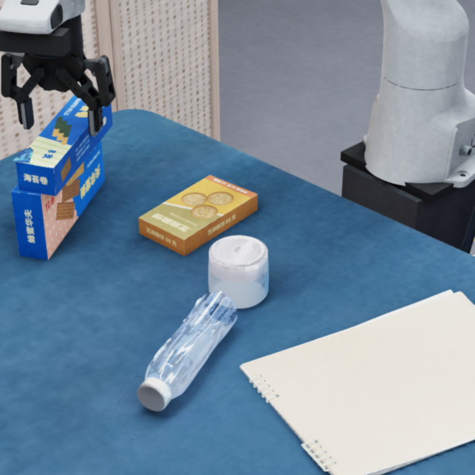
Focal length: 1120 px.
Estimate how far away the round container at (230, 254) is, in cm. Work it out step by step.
True size ~ 7.1 cm
Endpoints: (208, 254), (267, 254)
Size in pixels = 267 - 208 = 59 px
Distance = focal length * true size / size in pixels = 1120 * 7.1 / 59 = 134.8 cm
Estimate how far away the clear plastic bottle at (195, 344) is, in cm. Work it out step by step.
True size ~ 4.6 cm
Endpoints: (177, 330), (209, 355)
Size in pixels = sqrt((209 - 177)**2 + (355 - 330)**2) = 41 px
Distance = focal length * true size / size in pixels = 1120 * 4.6 / 41 = 125.7 cm
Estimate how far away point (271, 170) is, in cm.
162.8
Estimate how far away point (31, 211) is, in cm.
142.0
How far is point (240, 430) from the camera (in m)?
1.184
